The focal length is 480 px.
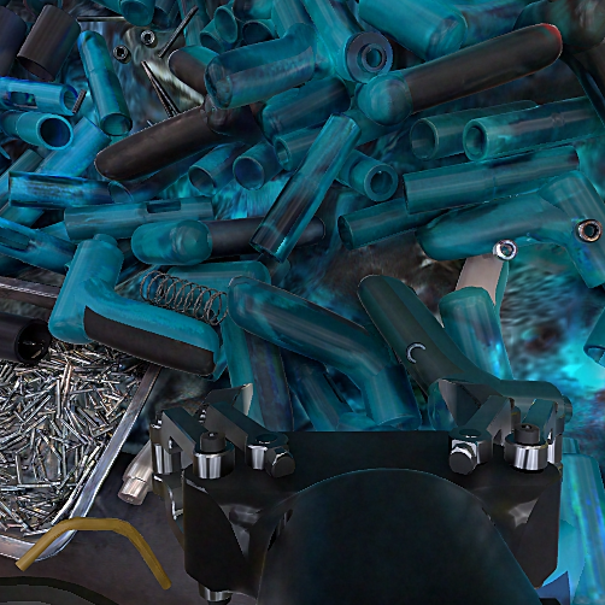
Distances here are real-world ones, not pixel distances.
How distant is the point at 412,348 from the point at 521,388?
0.217 ft

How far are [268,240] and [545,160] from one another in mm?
197

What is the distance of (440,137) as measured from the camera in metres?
0.33

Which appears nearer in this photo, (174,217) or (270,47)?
(270,47)

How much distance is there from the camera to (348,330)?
1.067 ft

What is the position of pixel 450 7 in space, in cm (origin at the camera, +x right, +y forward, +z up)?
(10.0, 31.6, 19.9)

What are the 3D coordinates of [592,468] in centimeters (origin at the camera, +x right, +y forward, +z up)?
(16.0, 25.9, -9.1)

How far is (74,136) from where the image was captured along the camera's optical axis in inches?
17.22

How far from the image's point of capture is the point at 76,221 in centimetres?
39.6

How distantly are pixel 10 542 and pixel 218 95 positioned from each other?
30.2 centimetres

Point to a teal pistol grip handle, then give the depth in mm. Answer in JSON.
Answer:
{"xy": [86, 293], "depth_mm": 349}

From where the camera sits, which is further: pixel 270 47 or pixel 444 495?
pixel 270 47

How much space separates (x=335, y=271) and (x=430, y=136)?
0.12m

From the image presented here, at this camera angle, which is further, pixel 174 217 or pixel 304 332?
pixel 174 217

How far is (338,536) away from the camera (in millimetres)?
74

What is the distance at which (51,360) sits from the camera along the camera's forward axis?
36.9cm

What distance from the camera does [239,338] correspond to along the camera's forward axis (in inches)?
13.10

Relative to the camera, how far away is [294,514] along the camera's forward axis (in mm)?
91
